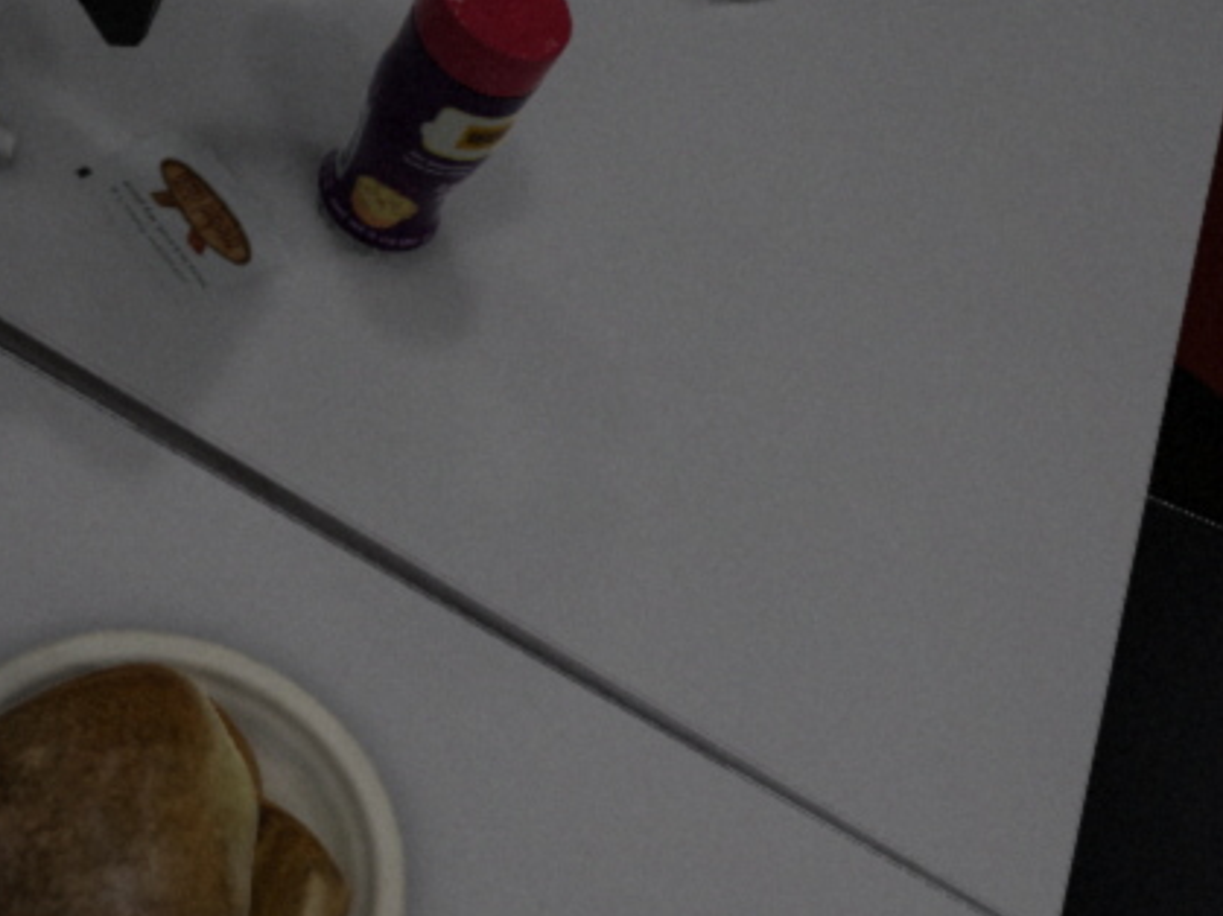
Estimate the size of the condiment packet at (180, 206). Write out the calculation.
Actual size ~ 6.0 cm
Edge pixels: (132, 146), (241, 282)
Apparent size = sqrt((241 - 132)**2 + (282 - 146)**2) = 174 px
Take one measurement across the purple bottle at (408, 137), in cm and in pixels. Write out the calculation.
Actual size ~ 4.5 cm
Edge pixels: (359, 105), (469, 177)
Apparent size = sqrt((469 - 359)**2 + (177 - 105)**2) = 131 px
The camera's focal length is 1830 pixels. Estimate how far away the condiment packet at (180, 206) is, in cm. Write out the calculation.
Depth = focal length * actual size / apparent size = 1830 * 6.0 / 174 = 63.1 cm
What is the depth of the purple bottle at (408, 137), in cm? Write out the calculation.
Depth = focal length * actual size / apparent size = 1830 * 4.5 / 131 = 62.9 cm
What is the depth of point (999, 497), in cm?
83.1
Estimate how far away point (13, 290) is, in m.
0.602
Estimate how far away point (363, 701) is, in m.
0.613
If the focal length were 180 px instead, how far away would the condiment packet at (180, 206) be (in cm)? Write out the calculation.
Depth = focal length * actual size / apparent size = 180 * 6.0 / 174 = 6.2 cm
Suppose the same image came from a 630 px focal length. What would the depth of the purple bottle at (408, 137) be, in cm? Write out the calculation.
Depth = focal length * actual size / apparent size = 630 * 4.5 / 131 = 21.6 cm
